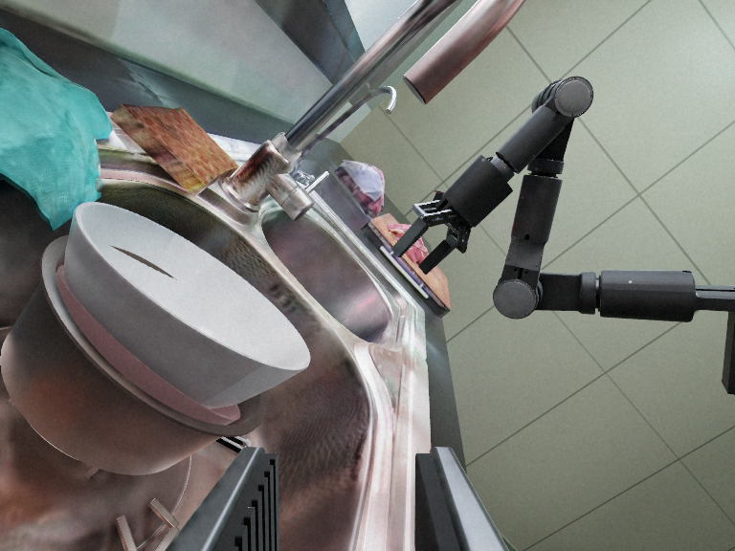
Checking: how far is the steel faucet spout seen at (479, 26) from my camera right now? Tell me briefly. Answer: About 24.5 cm.
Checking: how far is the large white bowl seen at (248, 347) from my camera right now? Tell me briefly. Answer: About 38.7 cm.
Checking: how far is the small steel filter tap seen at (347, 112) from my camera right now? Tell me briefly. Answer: About 55.2 cm.
